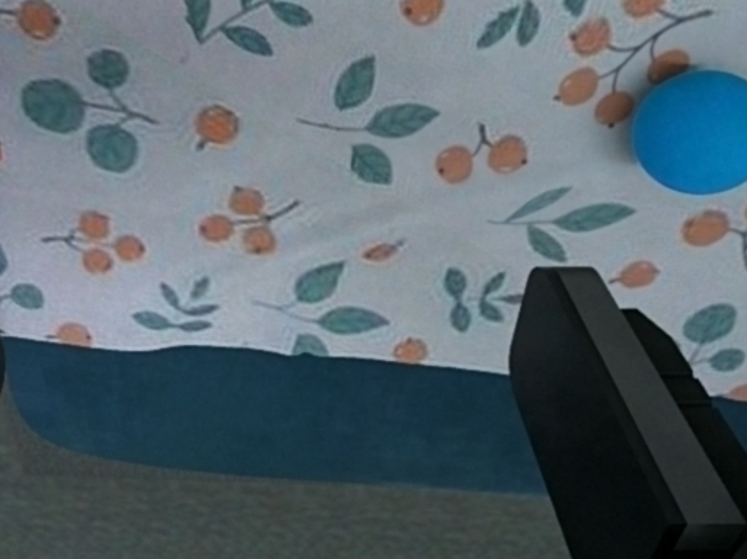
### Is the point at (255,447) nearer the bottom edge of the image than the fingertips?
Yes.

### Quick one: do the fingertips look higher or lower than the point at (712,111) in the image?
In the image, the fingertips appear lower than the point at (712,111).

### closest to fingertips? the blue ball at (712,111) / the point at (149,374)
Weighing the blue ball at (712,111) against the point at (149,374), the one closer to the hand is the blue ball at (712,111).

